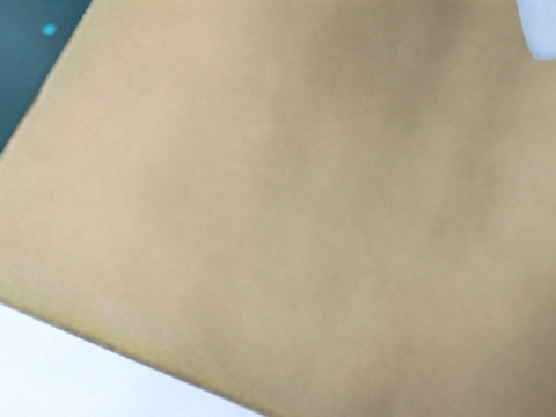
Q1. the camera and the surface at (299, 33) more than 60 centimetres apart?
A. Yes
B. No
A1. B. No

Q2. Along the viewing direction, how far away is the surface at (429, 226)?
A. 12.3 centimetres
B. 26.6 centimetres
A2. B. 26.6 centimetres

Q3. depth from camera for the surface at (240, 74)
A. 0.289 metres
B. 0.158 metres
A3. A. 0.289 metres

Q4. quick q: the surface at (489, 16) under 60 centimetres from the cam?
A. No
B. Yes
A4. B. Yes

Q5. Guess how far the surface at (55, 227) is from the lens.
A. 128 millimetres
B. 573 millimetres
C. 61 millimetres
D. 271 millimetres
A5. D. 271 millimetres

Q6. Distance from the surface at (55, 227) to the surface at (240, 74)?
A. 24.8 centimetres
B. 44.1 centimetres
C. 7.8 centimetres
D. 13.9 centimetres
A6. C. 7.8 centimetres

